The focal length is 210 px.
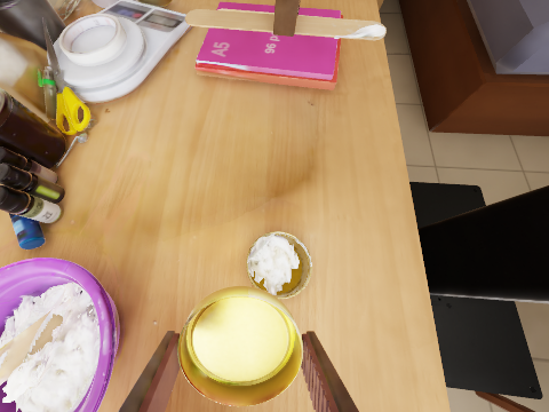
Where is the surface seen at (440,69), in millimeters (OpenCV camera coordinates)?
(797, -690, 1230)

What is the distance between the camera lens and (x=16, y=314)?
0.17m

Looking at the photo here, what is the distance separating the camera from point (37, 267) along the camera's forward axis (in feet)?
0.50

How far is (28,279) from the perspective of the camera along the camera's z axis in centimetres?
16.0

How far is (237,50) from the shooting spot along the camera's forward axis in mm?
318

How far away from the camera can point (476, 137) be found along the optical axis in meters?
1.29

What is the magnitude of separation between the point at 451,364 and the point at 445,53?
1356 mm

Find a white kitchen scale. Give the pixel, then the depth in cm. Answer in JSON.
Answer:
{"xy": [98, 85], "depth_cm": 26.7}

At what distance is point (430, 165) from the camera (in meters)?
1.21

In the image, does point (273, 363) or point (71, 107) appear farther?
point (71, 107)

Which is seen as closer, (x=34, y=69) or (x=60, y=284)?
(x=60, y=284)

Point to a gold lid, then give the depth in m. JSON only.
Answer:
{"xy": [215, 355], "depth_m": 0.115}

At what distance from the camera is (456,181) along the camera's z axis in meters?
1.19

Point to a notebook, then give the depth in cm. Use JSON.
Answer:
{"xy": [238, 73], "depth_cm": 31.6}

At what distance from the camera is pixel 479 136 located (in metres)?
1.30

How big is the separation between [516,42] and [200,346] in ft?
4.45

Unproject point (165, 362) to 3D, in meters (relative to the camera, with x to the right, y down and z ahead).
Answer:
(-0.052, 0.071, 0.089)

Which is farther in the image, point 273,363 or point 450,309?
point 450,309

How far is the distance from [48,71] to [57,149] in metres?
0.12

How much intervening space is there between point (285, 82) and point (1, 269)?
0.39 meters
